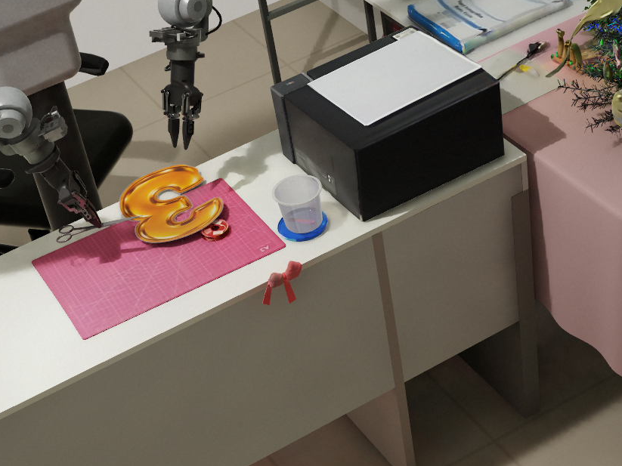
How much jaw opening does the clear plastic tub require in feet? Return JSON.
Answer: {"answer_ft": 0.3}
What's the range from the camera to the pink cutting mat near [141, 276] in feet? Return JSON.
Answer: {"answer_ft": 9.1}
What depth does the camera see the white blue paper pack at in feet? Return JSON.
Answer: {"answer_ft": 10.9}
